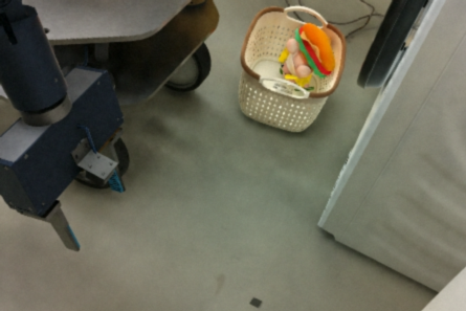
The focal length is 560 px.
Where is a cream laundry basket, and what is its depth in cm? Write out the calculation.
Location: (258, 76)
Edge pixels: (240, 50), (339, 83)
Size in the image = √((339 − 240)² + (83 − 50)²) = 104 px
Actual size ≈ 23.1 cm
Depth = focal length × actual size / size in the image = 560 × 23.1 / 104 = 124.4 cm
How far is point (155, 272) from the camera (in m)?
1.025
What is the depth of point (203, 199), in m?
1.154
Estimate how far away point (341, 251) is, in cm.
115.2
